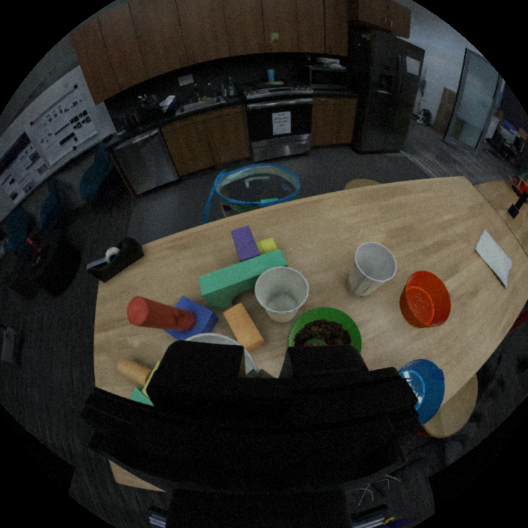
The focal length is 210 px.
The purple block at pixel (246, 236): how wide (inches)?

1.4 in

How far into the scene is the orange bowl at pixel (423, 312), counting from the camera (inches)?

13.3 in

